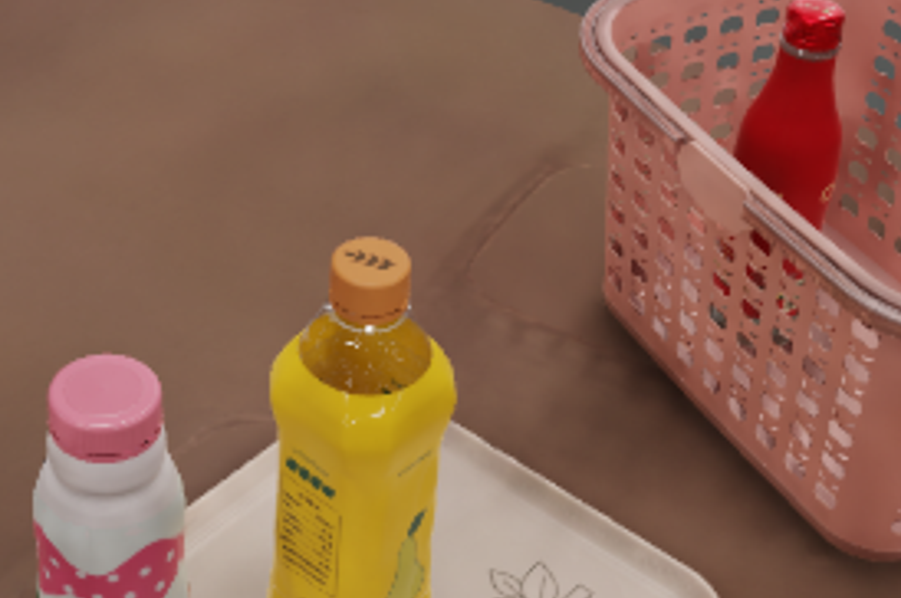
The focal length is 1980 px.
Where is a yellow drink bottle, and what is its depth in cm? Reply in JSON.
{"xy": [346, 504], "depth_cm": 75.1}
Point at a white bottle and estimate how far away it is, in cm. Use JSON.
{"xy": [93, 553], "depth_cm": 70.5}
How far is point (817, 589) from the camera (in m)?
0.888
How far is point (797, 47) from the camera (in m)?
0.920
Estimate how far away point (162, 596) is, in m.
0.728
